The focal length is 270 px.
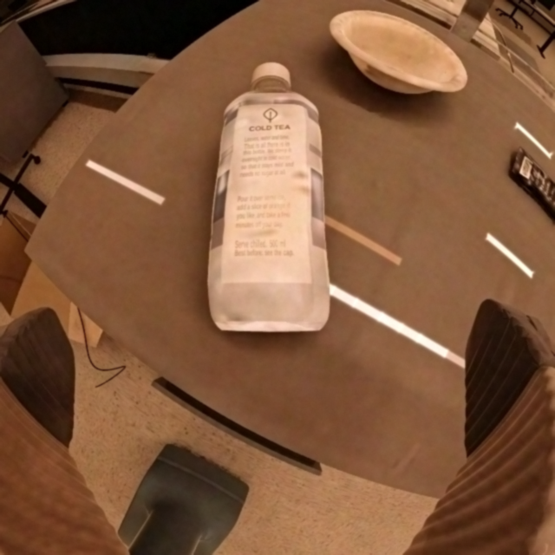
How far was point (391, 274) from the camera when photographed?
182mm

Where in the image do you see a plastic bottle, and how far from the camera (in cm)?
(268,159), 13.0 cm

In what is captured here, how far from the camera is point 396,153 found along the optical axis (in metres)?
0.20

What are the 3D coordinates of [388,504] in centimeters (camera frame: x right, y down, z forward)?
(51.7, 105.3, 86.8)

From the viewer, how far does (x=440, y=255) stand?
7.28 inches

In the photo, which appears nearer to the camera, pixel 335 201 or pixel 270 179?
pixel 270 179

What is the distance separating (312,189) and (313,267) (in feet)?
0.13

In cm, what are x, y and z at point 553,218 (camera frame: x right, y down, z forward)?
(32.3, -6.8, 19.2)

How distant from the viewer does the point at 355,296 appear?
0.587 feet

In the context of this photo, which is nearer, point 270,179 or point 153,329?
point 270,179

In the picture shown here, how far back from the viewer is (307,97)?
0.693 feet

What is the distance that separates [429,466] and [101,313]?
0.936 feet

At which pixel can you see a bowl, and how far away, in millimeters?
(367, 42), 216 millimeters

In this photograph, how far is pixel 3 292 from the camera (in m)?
0.80

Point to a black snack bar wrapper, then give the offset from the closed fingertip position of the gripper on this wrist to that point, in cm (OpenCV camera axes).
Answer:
[525,165], offset (28.6, -13.9, 10.6)

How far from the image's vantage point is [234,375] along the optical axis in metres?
0.17

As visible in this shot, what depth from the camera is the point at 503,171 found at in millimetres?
203

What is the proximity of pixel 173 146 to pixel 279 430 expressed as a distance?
23.6 centimetres

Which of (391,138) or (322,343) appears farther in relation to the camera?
(391,138)

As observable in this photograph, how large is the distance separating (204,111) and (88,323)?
807 millimetres
